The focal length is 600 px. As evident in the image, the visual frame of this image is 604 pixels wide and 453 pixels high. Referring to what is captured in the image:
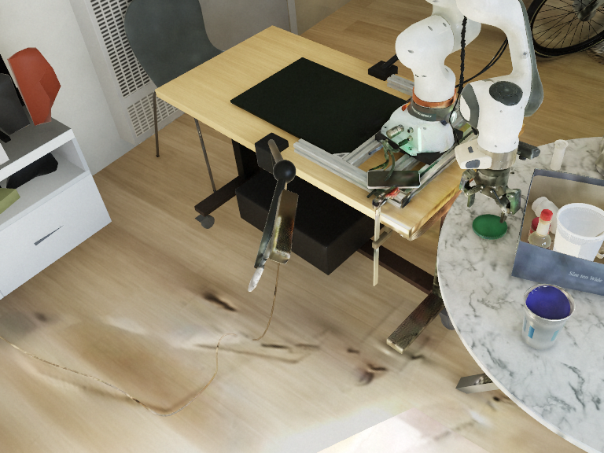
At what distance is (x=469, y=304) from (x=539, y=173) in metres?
0.408

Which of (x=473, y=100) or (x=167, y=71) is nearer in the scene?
(x=473, y=100)

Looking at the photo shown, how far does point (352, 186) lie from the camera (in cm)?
174.2

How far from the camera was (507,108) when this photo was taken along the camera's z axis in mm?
1222

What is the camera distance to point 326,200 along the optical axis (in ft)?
7.602

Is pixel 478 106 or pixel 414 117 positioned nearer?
pixel 478 106

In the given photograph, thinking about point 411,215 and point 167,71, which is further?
point 167,71

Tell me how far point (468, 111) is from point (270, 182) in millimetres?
1209

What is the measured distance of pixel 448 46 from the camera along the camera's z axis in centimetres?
151.8

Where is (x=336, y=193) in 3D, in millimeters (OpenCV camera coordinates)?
(102, -98, 1742)

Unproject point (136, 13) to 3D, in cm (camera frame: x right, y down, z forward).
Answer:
(-75.0, -96.3, 270.3)

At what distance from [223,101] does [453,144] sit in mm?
823

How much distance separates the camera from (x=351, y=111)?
198.8 cm

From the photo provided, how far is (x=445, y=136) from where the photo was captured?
1723mm

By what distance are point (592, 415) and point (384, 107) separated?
1167mm

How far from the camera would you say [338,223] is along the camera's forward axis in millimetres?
2224

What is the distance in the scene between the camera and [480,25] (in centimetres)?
156.2
